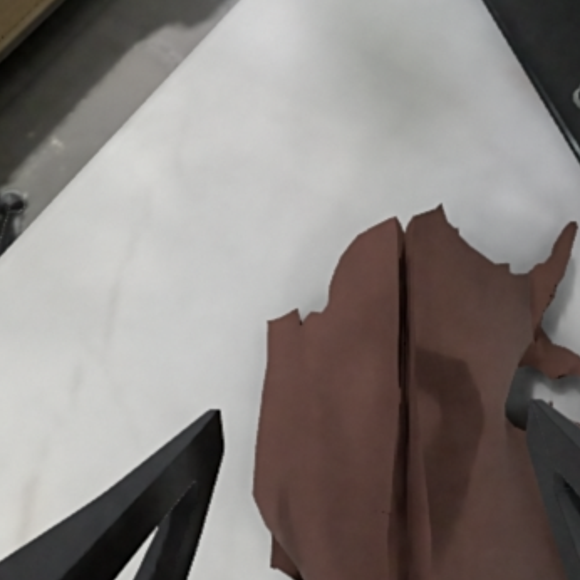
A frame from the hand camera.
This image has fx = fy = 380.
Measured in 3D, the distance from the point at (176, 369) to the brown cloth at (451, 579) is 13.1 cm.
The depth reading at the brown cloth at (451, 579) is 10.7 cm.
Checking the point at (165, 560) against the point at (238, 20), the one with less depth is the point at (165, 560).
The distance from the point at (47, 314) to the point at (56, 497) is 7.3 cm.
